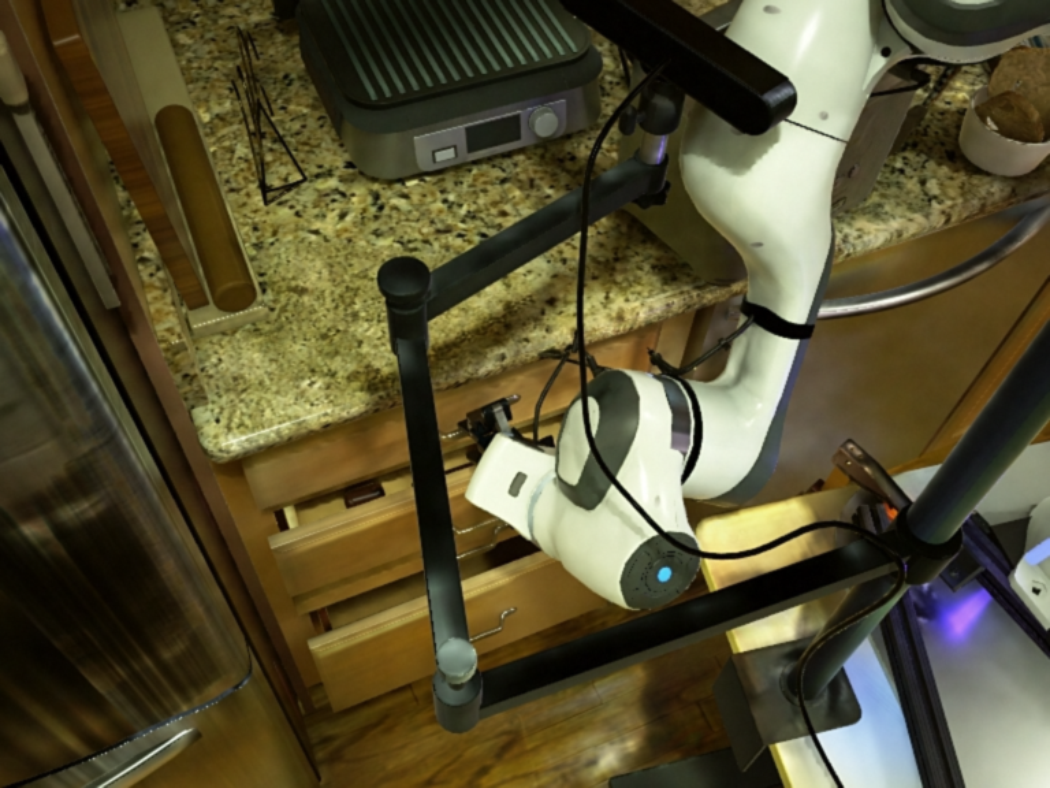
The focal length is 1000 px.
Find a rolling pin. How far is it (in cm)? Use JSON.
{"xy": [196, 196], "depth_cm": 97.9}
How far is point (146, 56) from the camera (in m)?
1.16
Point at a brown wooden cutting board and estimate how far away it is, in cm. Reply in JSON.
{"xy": [123, 125], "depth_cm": 76.3}
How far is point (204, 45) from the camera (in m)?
1.21
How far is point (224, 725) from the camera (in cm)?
104.9
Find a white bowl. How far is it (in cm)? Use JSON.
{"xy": [1006, 151], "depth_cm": 109.5}
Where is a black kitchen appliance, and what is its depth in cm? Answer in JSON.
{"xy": [421, 145], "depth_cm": 104.8}
